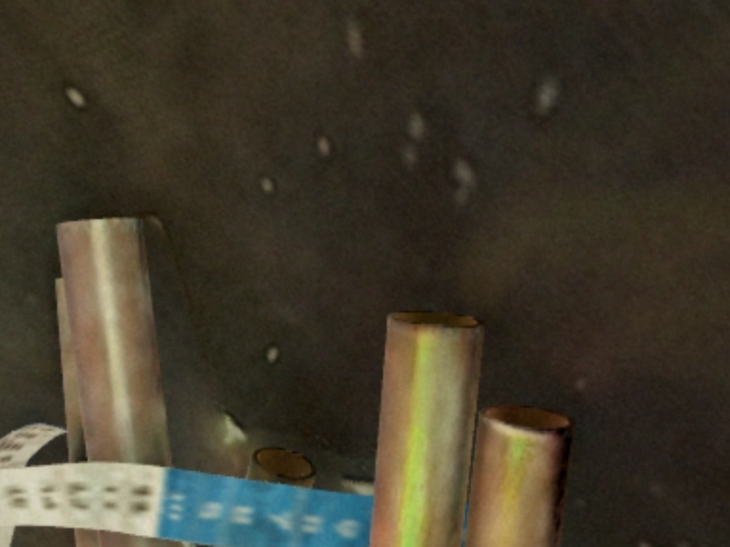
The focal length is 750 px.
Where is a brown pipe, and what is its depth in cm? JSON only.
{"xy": [111, 330], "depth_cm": 17.6}
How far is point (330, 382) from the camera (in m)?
0.212
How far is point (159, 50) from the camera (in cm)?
13.1
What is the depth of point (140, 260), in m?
0.180
